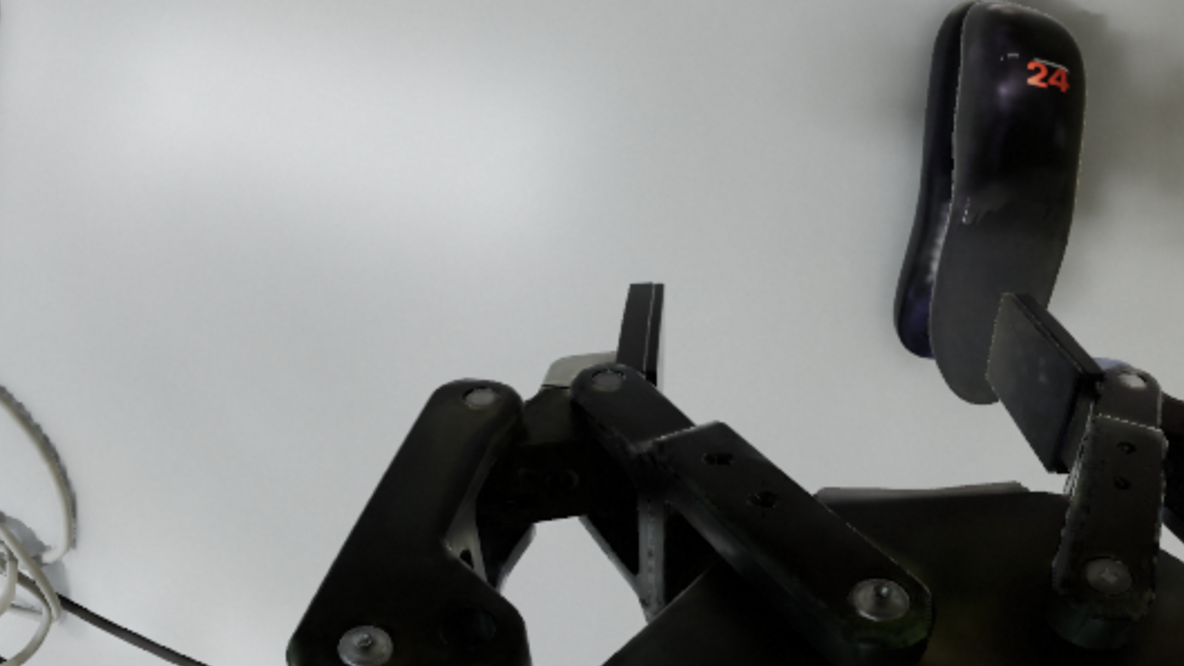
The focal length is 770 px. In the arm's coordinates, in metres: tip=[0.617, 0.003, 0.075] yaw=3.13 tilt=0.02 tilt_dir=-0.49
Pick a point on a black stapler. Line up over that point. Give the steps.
Black stapler: pixel (1010, 92)
Going straight down, the gripper lands at: (782, 182)
Offset right in the image ≈ 0.061 m
Offset up in the image ≈ 0.044 m
Image right, in the arm's axes = (cos(yaw), sin(yaw)) = (cos(3.13), sin(3.13)) = (-1.000, 0.012)
Image up, in the arm's axes = (-sin(yaw), cos(yaw)) = (-0.012, -1.000)
Move = offset right × image right + offset up × image up = 0.061 × (-1.000, 0.012) + 0.044 × (-0.012, -1.000) = (-0.062, -0.043) m
Goal = tip + move = (0.617, 0.003) + (-0.062, -0.043) = (0.555, -0.040) m
Length of the move = √((-0.062)² + (-0.043)²) = 0.075 m
Lined up already (within 0.02 m)? 0.075 ≥ 0.02, so no
